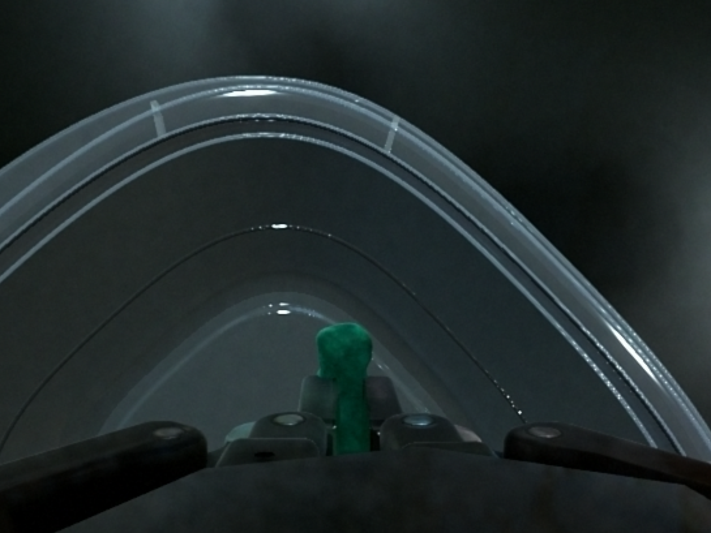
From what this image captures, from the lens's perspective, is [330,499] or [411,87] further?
[411,87]

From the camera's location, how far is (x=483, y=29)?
234mm

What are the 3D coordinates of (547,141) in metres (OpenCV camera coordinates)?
(0.057, -0.038, 0.232)

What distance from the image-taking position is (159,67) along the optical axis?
8.93 inches

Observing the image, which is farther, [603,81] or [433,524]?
[603,81]

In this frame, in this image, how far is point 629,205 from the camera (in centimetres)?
23.1

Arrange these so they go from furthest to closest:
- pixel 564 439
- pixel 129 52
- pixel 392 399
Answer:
pixel 129 52 > pixel 392 399 > pixel 564 439

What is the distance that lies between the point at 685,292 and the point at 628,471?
14.3cm

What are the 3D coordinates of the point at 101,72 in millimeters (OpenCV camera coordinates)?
(-76, -58, 226)

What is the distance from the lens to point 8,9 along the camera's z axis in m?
0.226

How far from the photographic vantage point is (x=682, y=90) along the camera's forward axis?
0.772 feet

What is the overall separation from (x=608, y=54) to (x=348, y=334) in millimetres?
134

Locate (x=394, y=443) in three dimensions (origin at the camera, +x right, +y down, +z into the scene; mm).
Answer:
(6, 26, 111)

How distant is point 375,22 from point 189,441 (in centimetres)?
15.8

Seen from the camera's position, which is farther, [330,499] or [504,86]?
[504,86]

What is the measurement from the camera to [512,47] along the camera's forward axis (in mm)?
234

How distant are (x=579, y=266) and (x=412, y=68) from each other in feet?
0.254

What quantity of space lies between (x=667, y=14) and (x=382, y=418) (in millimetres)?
174

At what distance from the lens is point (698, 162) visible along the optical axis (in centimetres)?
23.4

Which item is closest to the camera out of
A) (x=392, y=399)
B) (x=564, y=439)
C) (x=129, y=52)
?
(x=564, y=439)

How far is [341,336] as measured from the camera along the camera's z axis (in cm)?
16.0

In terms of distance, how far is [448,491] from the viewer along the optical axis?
0.094ft

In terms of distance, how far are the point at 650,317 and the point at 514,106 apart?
0.243ft
